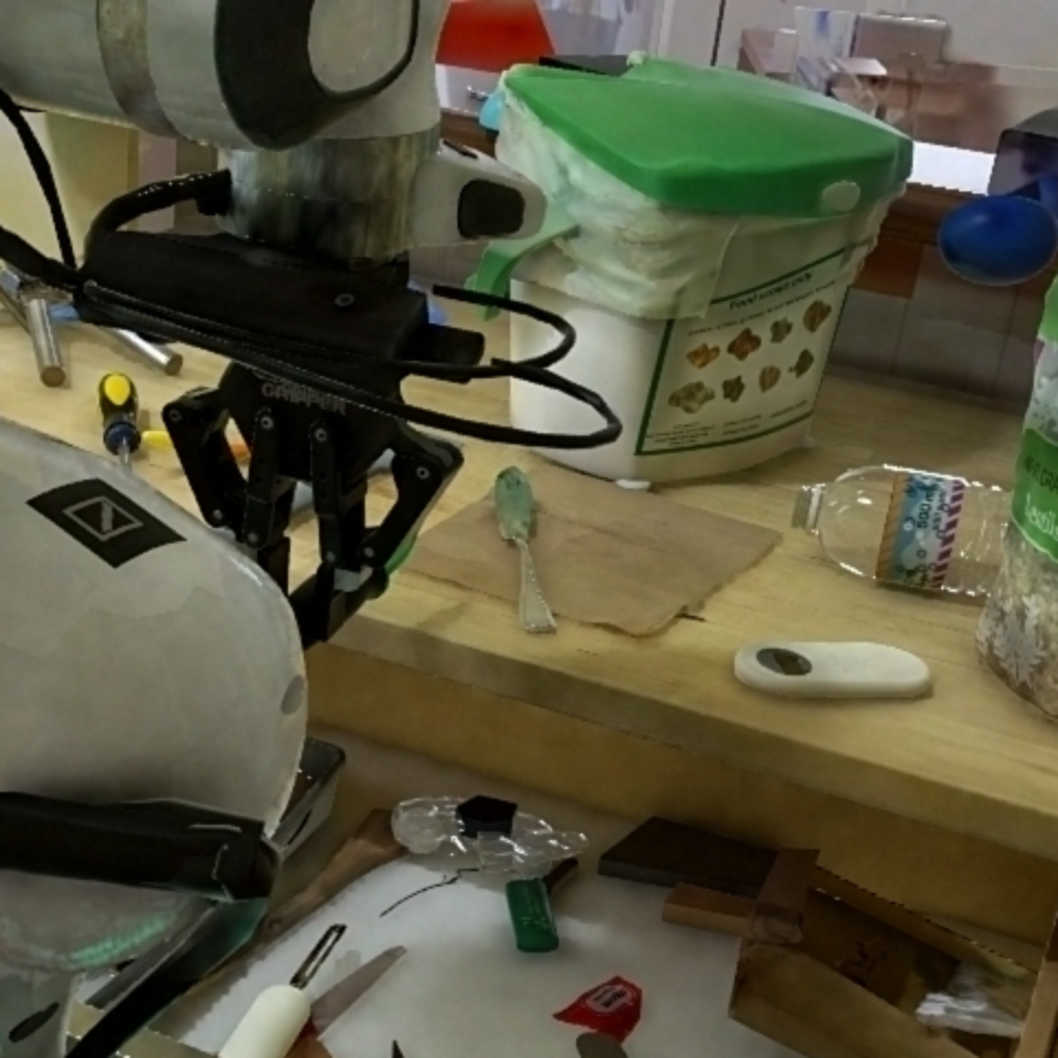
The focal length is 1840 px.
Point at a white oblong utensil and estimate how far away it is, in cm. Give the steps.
Position in the image: (900, 678)
Edge pixels: (735, 669), (928, 669)
Size in the image = 928 - 735 = 193 px
Physical size ≈ 10.3 cm
Depth = focal length · physical size / size in the image = 1840 · 10.3 / 193 = 98.2 cm
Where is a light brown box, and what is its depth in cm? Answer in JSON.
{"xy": [856, 1041], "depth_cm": 92.2}
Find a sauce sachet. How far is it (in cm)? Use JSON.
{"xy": [599, 1006], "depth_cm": 99.9}
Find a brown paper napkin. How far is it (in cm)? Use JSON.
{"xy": [583, 546], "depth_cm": 107.7}
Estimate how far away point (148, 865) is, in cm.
33.0
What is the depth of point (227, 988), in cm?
98.9
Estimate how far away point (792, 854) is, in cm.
102.7
